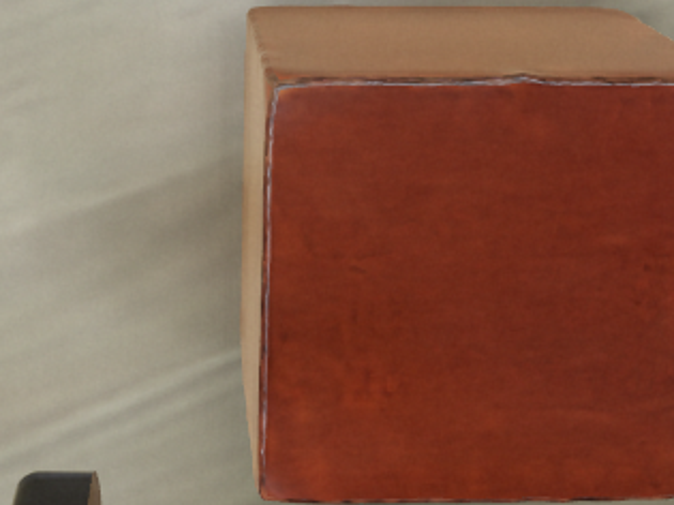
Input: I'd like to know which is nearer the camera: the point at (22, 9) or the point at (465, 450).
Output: point at (465, 450)
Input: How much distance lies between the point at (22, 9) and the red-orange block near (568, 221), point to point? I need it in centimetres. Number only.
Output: 8.2
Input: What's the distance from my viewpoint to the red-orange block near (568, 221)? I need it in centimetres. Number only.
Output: 18.4
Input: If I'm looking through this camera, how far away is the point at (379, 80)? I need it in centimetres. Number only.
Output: 17.7
